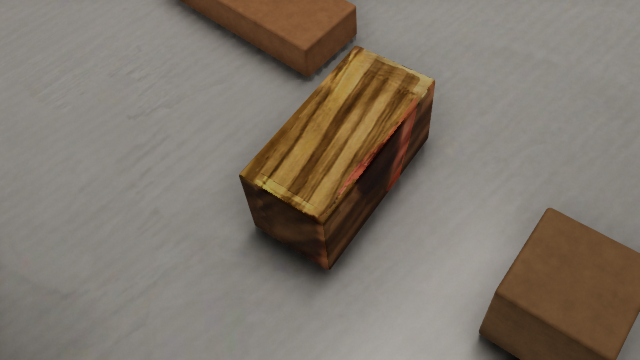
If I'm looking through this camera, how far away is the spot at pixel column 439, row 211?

I'd estimate 19.1cm.

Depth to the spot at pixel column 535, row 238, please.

That's 15.1cm.

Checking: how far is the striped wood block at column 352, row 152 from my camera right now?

I'd say 16.9cm.

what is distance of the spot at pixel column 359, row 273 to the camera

It's about 18.1cm away.

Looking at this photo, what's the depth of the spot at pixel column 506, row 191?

About 19.3cm from the camera.

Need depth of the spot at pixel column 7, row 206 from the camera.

About 20.3cm from the camera.

